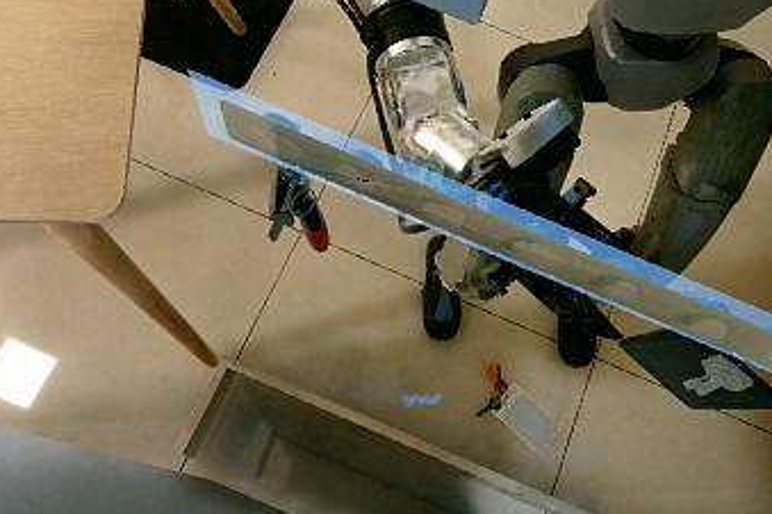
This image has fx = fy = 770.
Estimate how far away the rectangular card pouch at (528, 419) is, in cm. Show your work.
Real size ≈ 11.2 cm
Edges: (503, 397), (550, 439)
Size in the image = √((550 − 503)² + (439 − 397)²) = 63 px
Distance from the camera = focal length × real size ÷ size in the image = 770 × 11.2 ÷ 63 = 136.9 cm
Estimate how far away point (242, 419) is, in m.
1.332
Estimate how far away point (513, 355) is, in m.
1.427
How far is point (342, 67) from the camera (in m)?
1.605
